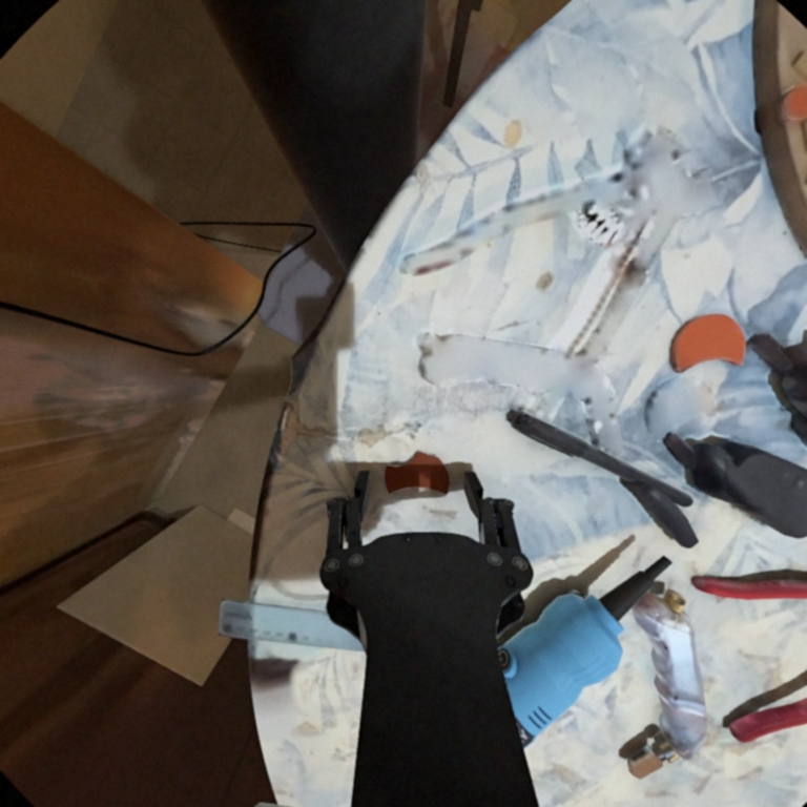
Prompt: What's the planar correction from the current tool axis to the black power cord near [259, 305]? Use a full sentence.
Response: The sideways and vertical offset from the gripper's axis to the black power cord near [259, 305] is 22.4 cm to the left and 11.4 cm up.

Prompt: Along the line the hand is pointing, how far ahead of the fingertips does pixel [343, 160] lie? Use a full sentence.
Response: Measured along the approach axis, the fingertips are short of pixel [343, 160] by 9.9 cm.

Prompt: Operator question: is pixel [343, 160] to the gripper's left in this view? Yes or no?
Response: yes

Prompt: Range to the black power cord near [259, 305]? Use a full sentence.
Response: Seen from the camera, the black power cord near [259, 305] lies at a depth of 37.3 cm.

